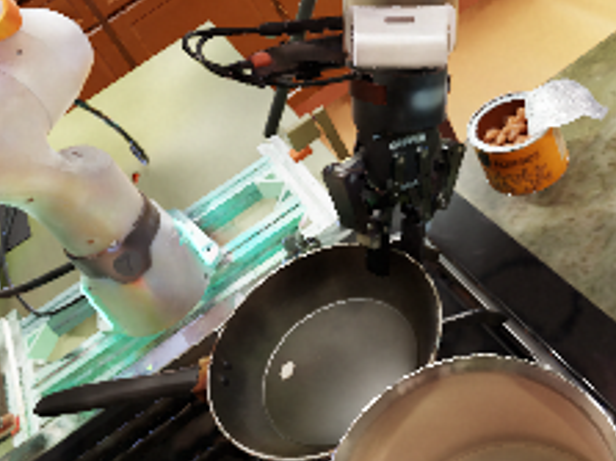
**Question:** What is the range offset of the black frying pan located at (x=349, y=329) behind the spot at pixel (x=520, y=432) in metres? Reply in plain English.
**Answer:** 0.143 m more distance.

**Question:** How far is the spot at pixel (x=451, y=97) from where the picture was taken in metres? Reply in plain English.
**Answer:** Depth: 2.506 m.

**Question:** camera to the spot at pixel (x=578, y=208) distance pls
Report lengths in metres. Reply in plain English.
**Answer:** That's 0.786 m.

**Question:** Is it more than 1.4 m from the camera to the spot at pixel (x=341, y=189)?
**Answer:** No

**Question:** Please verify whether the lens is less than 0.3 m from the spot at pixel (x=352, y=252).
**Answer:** No

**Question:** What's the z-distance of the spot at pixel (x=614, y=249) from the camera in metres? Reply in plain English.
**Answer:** The depth is 0.737 m.

